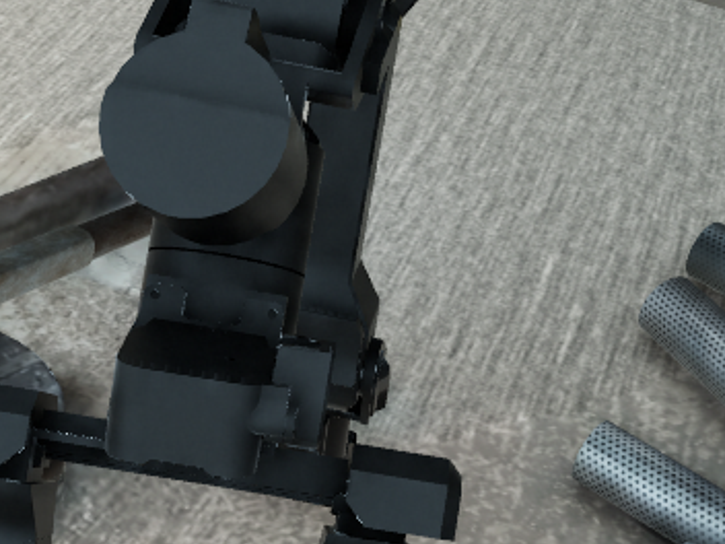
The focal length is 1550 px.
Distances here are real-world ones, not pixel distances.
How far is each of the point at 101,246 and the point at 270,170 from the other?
0.64 m

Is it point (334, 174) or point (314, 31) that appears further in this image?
point (334, 174)

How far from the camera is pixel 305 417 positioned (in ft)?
1.57

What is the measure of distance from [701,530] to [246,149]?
1.885ft

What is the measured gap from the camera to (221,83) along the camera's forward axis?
1.513ft

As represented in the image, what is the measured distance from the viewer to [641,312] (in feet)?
3.68

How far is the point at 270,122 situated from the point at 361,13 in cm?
10.4

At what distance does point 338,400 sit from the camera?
2.902 feet

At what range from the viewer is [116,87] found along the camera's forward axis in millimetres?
461

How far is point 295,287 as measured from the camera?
0.54 m

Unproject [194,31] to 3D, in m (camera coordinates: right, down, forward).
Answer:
(-0.050, -0.071, 0.464)

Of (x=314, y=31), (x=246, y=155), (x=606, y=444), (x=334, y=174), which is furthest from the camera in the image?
(x=606, y=444)

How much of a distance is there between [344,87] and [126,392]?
126 millimetres

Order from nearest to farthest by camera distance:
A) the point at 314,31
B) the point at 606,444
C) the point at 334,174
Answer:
the point at 314,31 → the point at 334,174 → the point at 606,444

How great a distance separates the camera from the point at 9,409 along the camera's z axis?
51.6 centimetres

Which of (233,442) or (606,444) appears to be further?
(606,444)

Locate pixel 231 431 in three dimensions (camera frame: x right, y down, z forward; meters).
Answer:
(-0.040, 0.049, 0.469)

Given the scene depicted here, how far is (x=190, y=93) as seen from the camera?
1.513 feet

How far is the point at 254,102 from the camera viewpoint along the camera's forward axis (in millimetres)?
460

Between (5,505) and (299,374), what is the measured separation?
0.12 m

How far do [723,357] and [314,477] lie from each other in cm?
58.7

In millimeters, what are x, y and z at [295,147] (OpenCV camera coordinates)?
(-21, -38, 477)
